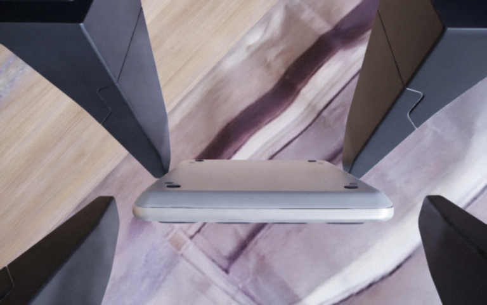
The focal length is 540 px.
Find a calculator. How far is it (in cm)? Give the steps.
Pixel: (201, 197)
Opposite edges: (143, 191), (383, 192)
Apparent size = sqrt((383 - 143)**2 + (192 - 191)**2) = 240 px
True size ~ 5.2 cm
Depth = focal length * true size / apparent size = 540 * 5.2 / 240 = 11.7 cm
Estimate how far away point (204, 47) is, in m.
0.604
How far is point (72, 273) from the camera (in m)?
0.109
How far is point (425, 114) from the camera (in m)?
0.133
